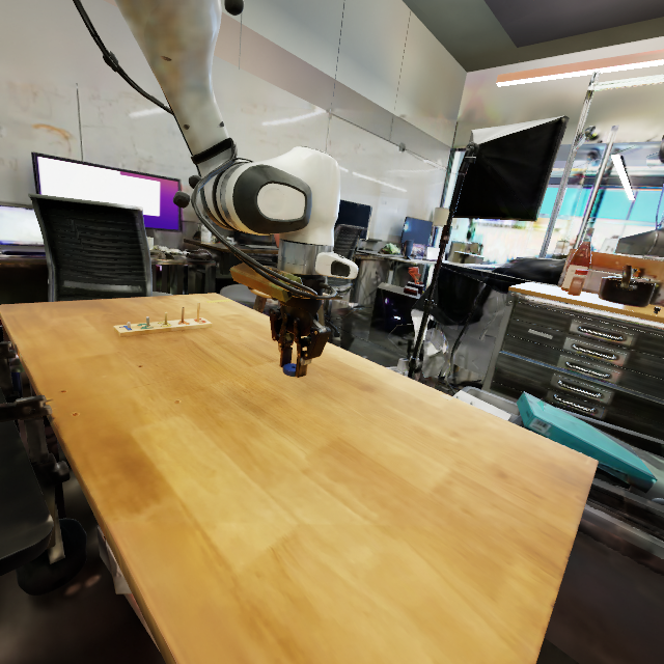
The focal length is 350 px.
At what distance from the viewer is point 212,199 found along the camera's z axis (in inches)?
19.74

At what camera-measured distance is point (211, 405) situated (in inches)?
22.23

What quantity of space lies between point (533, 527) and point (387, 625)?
226 millimetres

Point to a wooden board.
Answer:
(151, 328)

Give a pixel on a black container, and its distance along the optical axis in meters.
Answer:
[623,295], 1.352 meters

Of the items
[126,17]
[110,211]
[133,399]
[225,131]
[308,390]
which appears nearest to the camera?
[126,17]

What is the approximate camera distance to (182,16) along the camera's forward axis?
35.1 cm

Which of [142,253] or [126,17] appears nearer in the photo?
[126,17]

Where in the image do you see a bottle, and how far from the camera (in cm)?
(583, 256), 151.3 cm

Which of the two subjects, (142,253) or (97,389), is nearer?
(97,389)

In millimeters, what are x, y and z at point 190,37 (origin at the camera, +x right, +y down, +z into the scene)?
(-152, -315, 374)

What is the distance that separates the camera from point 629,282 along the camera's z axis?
129.8 cm

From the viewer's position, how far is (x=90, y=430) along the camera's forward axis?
46.7 centimetres

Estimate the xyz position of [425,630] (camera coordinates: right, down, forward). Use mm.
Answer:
(77, 244, 285)

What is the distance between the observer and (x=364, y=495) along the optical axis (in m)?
0.42

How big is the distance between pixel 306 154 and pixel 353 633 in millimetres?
531

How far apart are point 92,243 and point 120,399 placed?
4.746 ft

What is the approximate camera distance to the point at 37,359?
2.076ft

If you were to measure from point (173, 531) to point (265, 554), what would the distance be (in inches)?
3.65

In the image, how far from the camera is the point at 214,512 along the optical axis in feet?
1.21
